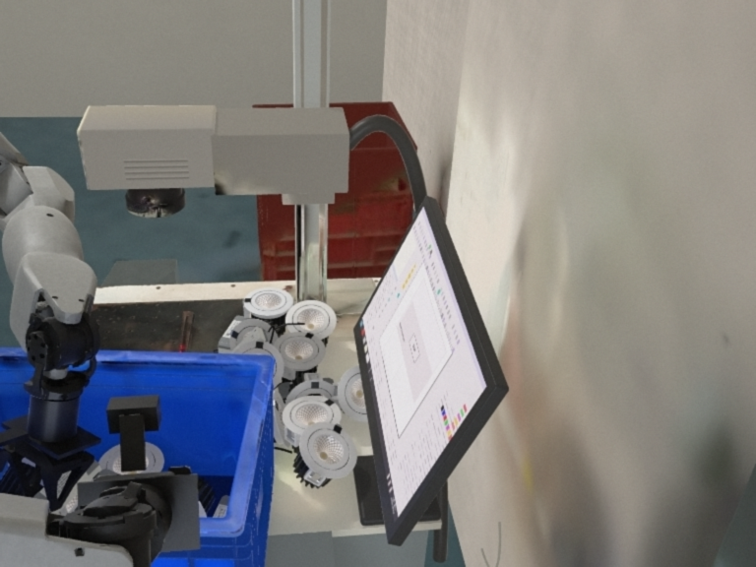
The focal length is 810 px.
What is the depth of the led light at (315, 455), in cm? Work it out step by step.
Physical size ≈ 9.3 cm
Edge pixels: (294, 467), (351, 438)
Size in pixels = sqrt((351 - 294)^2 + (467 - 438)^2) = 64 px
Depth = focal length * physical size / size in pixels = 810 * 9.3 / 64 = 117.7 cm
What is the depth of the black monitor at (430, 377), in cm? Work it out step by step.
Physical size ≈ 45.8 cm
Edge pixels: (430, 521), (432, 198)
Size in pixels = sqrt((432 - 430)^2 + (521 - 198)^2) = 323 px
Depth = focal length * physical size / size in pixels = 810 * 45.8 / 323 = 114.9 cm
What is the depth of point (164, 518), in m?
0.670
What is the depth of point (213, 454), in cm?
115.3
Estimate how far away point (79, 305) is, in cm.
95.9
